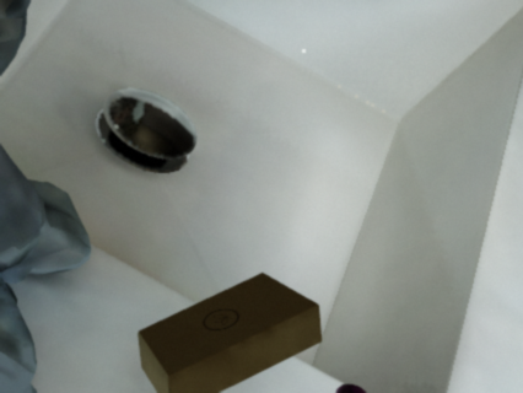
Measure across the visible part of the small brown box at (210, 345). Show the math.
Physical span ~ 8.5 cm
Endpoints: (147, 376), (309, 299)
Apparent span = sqrt((309 - 147)**2 + (376 - 299)**2) = 179 px
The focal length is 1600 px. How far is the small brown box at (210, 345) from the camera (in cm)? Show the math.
Distance from the camera = focal length * physical span / apparent span = 1600 * 8.5 / 179 = 76.0 cm
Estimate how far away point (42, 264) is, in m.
0.77
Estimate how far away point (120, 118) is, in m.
1.09
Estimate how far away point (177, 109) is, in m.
1.13
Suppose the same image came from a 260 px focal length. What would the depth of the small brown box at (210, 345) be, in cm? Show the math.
Distance from the camera = focal length * physical span / apparent span = 260 * 8.5 / 179 = 12.3 cm
